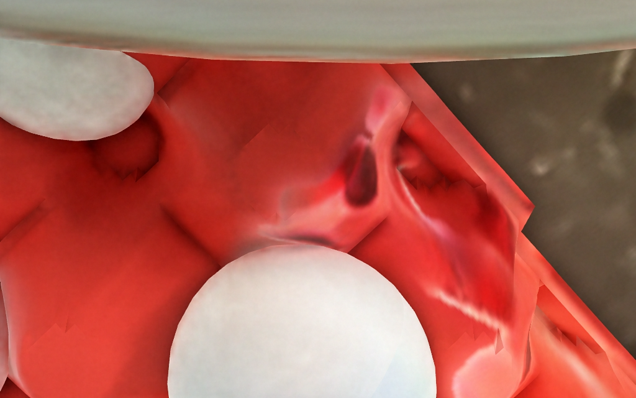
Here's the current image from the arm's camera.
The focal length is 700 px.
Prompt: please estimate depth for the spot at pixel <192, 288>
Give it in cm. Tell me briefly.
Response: Around 13.0 cm.

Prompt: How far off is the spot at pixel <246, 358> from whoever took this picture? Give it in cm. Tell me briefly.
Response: About 9.8 cm.

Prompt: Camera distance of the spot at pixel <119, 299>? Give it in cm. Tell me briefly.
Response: Somewhere near 11.7 cm.

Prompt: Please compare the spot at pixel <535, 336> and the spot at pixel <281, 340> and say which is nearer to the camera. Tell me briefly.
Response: Closer: the spot at pixel <281, 340>

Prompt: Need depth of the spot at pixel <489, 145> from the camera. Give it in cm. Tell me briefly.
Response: Roughly 15.8 cm from the viewpoint.

